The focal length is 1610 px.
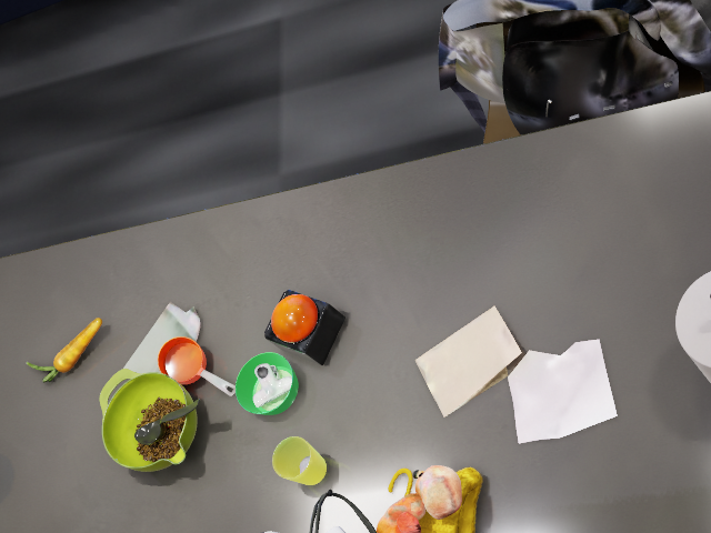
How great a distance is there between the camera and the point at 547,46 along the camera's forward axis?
9.750 ft

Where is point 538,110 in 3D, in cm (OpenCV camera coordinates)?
(33.6, -28.7, 296.1)

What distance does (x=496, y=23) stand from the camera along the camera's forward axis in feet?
10.090

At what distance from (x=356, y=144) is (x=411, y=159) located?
0.179 m

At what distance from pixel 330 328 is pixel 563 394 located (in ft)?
1.530

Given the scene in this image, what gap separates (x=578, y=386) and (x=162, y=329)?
0.874 m

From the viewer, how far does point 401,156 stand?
13.783 ft

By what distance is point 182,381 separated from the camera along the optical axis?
3.034 m

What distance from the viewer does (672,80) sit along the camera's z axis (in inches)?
114.04

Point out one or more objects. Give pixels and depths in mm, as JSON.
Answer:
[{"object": "spoon", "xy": [158, 432], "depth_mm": 3051}, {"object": "small green bowl", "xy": [250, 382], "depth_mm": 3006}, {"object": "push-button buzzer", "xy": [309, 339], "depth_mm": 2911}, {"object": "large green bowl", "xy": [124, 410], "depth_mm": 3070}, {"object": "beige rectangular sheet", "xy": [469, 358], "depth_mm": 2838}]

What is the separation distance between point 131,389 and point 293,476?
0.393 m

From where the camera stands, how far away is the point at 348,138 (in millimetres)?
4299

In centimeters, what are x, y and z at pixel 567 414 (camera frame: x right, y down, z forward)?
(35.7, 25.0, 271.8)

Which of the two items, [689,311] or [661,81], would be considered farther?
[661,81]

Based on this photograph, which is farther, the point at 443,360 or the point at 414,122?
the point at 414,122

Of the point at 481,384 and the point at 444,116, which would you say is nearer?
the point at 481,384

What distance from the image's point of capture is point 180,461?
9.631ft

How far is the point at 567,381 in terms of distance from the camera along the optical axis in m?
2.741
